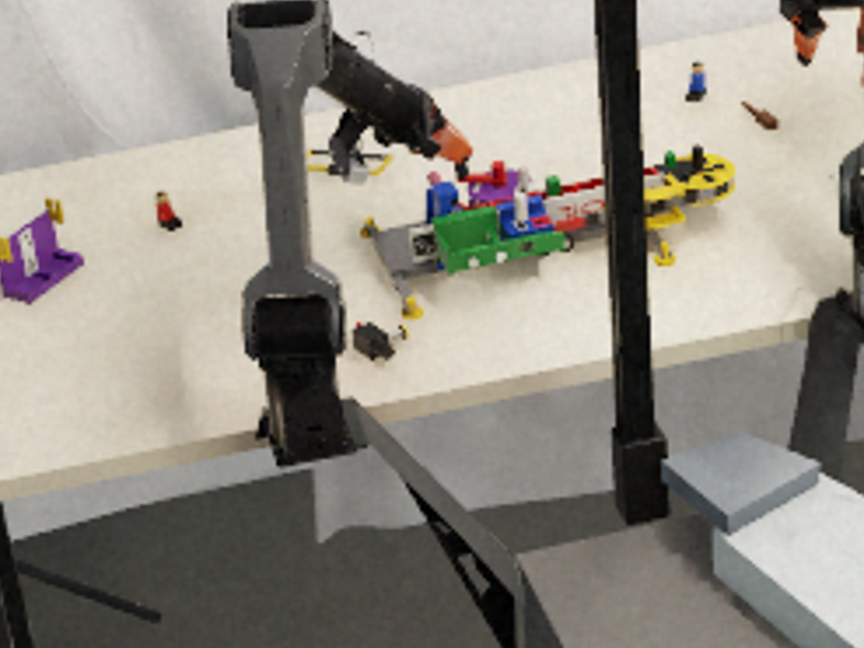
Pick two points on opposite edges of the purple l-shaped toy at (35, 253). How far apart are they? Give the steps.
Real span: about 7.7 cm
Edge pixels: (17, 227), (55, 283)
Span in the image = sqrt((55 - 17)^2 + (283 - 227)^2) = 68 px
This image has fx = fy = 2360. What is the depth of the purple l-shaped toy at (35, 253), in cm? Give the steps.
Depth = focal length * real span / span in the image = 2360 * 7.7 / 68 = 267.2 cm
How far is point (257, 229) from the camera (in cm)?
276.8
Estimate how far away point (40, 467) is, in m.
2.414
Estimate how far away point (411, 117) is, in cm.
256.2
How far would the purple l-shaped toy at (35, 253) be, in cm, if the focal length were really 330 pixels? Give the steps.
Depth = focal length * real span / span in the image = 330 * 7.7 / 68 = 37.4 cm
